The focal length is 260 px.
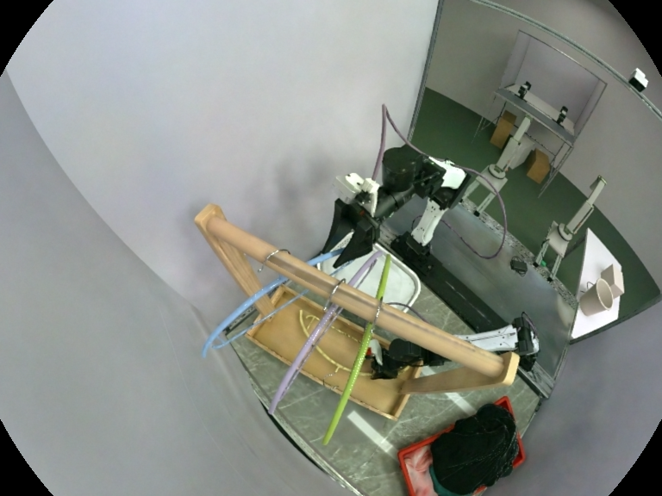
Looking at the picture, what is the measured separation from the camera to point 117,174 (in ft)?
1.007

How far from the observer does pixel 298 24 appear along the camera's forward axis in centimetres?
34.7

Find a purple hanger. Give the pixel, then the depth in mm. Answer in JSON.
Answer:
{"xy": [287, 379], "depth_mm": 363}

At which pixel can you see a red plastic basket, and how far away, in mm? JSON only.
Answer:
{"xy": [434, 437], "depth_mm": 593}

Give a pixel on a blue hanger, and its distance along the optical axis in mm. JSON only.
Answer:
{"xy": [216, 332], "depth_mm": 402}

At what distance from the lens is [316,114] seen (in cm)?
55.3

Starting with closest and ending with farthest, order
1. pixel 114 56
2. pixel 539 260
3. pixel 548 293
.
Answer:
pixel 114 56 → pixel 548 293 → pixel 539 260

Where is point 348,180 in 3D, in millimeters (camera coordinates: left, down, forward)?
(-26, -101, 374)

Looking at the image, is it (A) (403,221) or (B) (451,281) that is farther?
(A) (403,221)

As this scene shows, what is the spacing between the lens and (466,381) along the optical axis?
34.9 centimetres

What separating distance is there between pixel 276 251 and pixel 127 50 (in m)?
0.375

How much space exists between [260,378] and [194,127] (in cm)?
75.6

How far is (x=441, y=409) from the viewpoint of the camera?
70.3 centimetres

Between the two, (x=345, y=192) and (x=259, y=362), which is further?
(x=259, y=362)

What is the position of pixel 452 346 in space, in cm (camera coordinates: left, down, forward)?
(-15.6, 12.7, 28.9)

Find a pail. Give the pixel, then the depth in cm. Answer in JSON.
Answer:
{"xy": [590, 300], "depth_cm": 89.4}

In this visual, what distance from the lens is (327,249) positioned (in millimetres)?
493

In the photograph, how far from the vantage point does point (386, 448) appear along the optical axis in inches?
25.19

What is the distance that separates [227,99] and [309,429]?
2.950 ft

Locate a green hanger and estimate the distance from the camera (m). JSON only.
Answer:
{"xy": [346, 392], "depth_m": 0.340}

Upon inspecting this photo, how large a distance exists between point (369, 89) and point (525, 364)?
1.132 m

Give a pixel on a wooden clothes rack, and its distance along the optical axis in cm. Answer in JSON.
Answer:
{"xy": [484, 375], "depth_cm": 30.4}

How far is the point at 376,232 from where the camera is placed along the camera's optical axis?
443 millimetres
